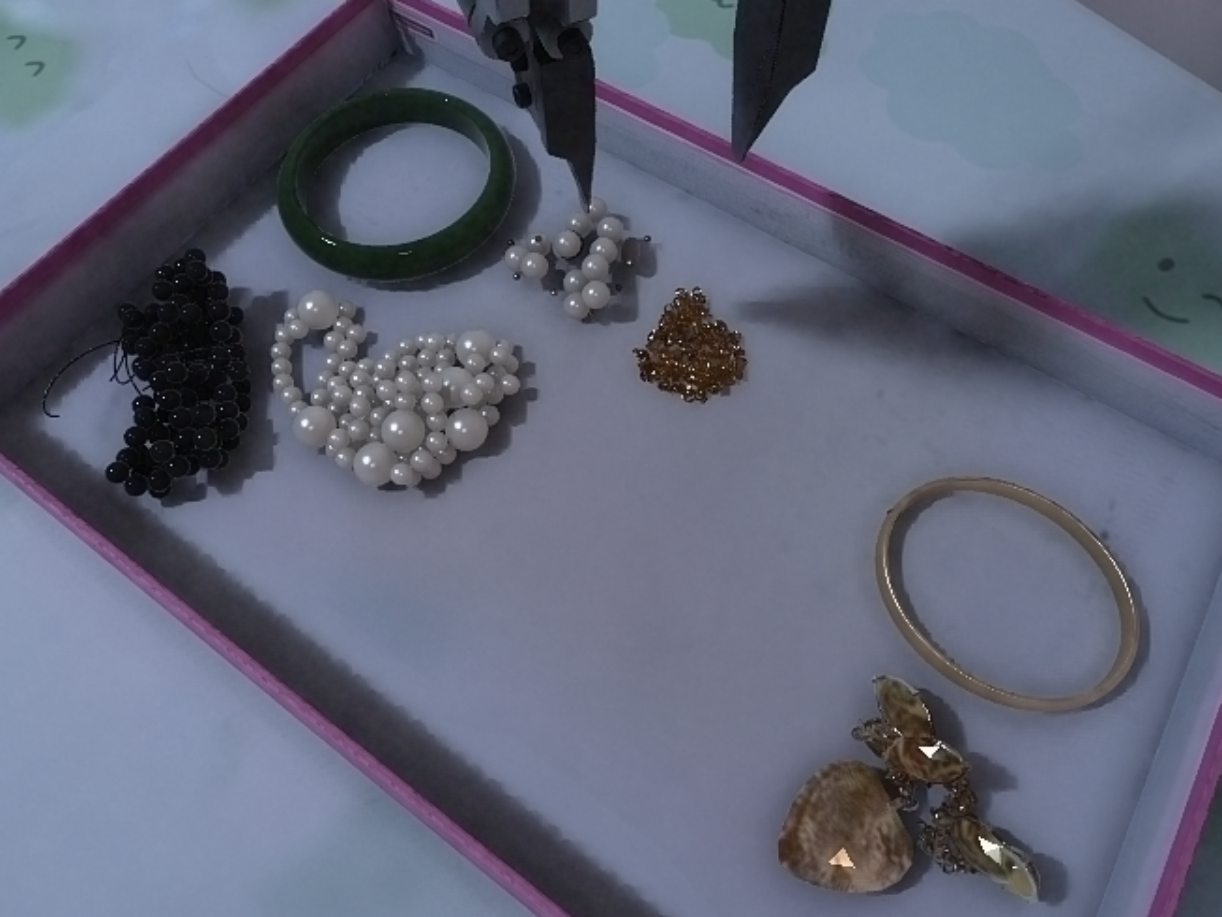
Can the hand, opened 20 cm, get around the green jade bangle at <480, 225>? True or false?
True
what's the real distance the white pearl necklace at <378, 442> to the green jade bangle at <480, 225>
7.5 cm
